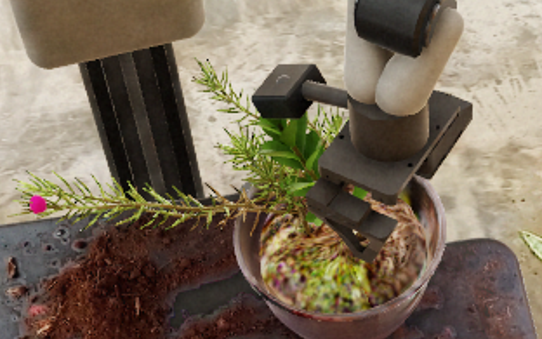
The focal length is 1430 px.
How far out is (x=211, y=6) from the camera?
8.218 ft

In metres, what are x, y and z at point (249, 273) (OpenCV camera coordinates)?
(-0.017, 0.083, 1.143)

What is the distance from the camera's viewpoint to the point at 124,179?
5.367 feet

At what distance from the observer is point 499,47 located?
2380mm

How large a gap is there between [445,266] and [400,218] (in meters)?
0.096

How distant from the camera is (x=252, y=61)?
2.413 m

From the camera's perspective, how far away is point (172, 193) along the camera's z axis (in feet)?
5.572

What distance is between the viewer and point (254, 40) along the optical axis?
244.3 cm

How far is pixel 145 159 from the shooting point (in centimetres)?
163.9

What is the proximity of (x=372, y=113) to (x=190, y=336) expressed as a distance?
33.6 cm

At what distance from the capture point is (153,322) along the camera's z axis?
1247mm

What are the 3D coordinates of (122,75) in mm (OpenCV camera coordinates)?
(-158, -100, 1527)

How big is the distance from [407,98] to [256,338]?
337 millimetres

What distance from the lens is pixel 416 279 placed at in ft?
3.798

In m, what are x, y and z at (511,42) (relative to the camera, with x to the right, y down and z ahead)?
(0.399, -0.210, 2.386)
